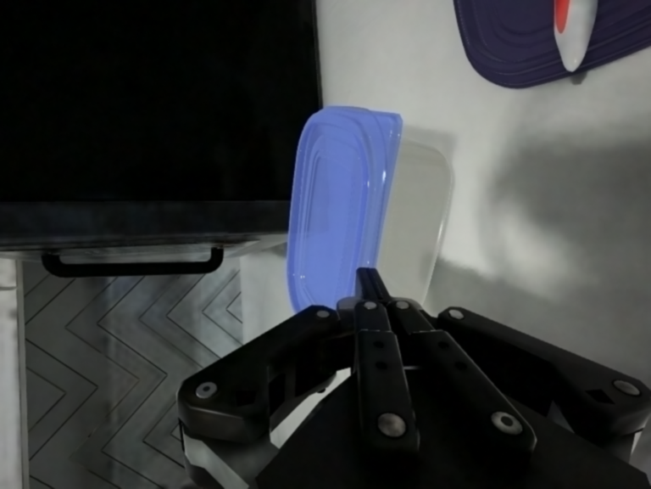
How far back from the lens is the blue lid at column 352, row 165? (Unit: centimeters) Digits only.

18.3

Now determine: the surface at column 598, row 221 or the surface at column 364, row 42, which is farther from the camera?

surface at column 364, row 42

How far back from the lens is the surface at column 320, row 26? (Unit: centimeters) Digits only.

38.3

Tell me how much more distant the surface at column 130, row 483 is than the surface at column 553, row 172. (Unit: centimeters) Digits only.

65.8

